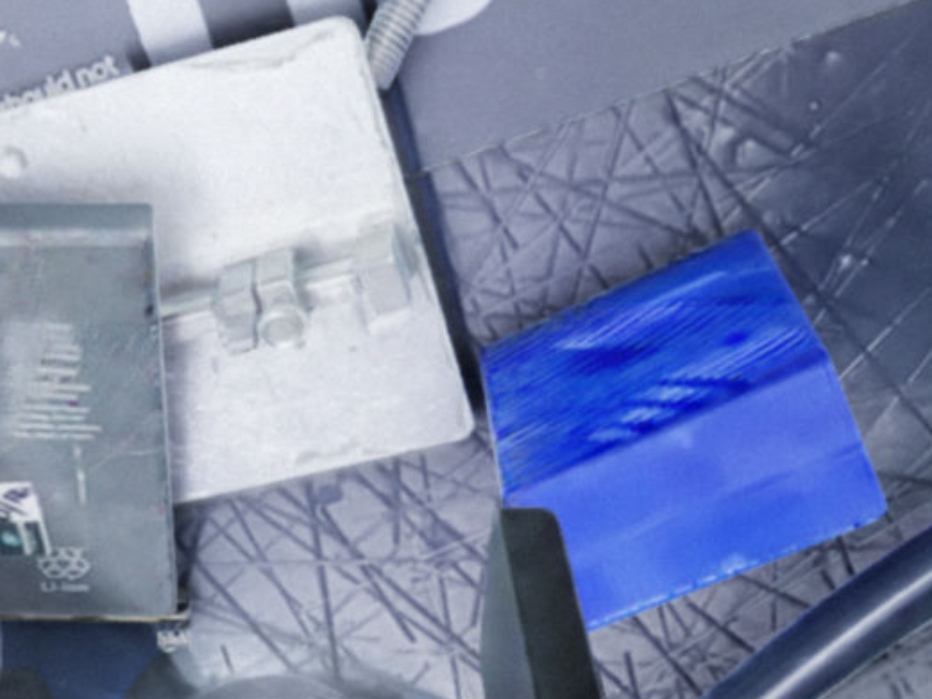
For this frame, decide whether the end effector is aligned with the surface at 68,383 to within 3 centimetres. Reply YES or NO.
NO
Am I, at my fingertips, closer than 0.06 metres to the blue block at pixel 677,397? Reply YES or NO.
NO
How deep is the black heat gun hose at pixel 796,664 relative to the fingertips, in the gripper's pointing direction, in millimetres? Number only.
74
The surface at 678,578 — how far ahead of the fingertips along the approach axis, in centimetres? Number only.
5.6
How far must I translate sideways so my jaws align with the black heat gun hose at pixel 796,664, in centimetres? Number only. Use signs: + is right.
9.5
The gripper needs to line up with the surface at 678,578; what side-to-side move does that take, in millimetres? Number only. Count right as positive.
66
